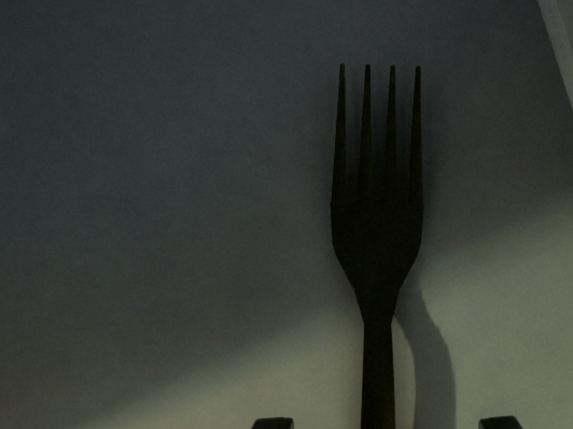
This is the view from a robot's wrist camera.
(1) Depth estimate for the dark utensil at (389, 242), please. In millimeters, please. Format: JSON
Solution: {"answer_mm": 252}
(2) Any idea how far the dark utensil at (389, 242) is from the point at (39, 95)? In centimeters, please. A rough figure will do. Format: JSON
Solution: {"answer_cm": 11}
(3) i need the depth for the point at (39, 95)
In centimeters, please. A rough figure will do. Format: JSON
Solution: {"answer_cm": 28}
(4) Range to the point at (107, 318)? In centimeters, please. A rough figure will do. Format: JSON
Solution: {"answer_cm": 25}
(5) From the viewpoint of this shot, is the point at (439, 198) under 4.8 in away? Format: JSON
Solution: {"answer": false}
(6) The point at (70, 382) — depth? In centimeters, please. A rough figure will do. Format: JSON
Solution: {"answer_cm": 24}
